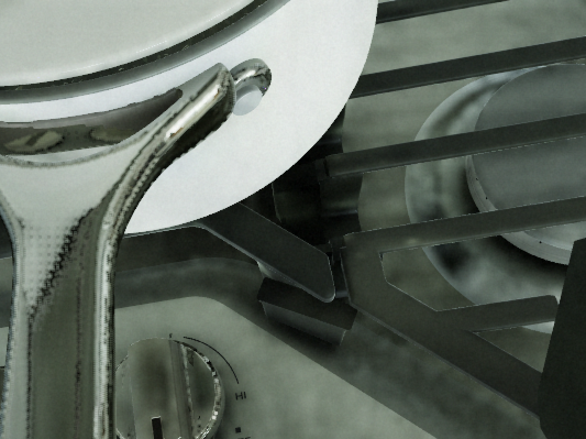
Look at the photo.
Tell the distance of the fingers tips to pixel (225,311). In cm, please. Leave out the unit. 22.9
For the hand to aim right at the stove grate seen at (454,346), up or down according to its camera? down
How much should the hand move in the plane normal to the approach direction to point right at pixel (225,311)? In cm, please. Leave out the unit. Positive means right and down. [-0.3, 11.4]
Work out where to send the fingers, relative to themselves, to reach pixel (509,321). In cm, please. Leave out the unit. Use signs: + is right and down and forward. [9.6, 9.6, 16.0]
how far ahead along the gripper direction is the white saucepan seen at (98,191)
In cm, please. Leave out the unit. 10.0
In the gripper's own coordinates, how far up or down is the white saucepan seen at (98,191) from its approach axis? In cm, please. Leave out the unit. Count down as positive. 2.5
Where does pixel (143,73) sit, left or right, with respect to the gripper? left
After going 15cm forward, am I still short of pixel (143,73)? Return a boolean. false
